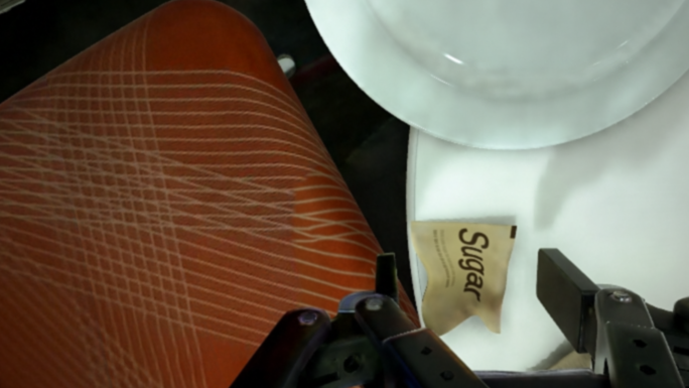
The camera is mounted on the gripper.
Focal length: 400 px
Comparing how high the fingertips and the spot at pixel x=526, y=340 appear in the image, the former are higher.
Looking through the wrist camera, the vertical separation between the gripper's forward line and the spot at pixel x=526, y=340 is 5 centimetres down.
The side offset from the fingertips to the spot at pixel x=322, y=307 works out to 10 centimetres left.
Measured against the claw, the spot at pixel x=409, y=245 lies left.
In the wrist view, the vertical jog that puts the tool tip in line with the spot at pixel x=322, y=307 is 18 centimetres down.
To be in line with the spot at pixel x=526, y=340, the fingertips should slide 4 centimetres right.
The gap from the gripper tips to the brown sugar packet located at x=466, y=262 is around 2 centimetres.
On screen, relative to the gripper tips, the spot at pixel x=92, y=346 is lower.
